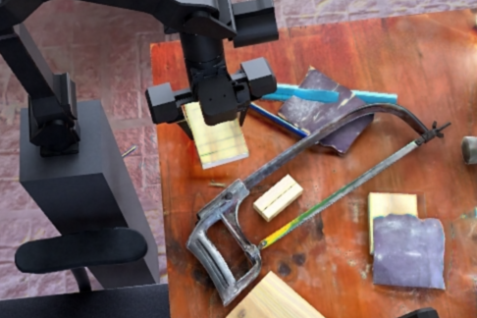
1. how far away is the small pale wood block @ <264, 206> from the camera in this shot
101.6 centimeters
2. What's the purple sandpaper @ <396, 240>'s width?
10.1 centimeters
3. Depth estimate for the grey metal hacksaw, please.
99.6 centimeters
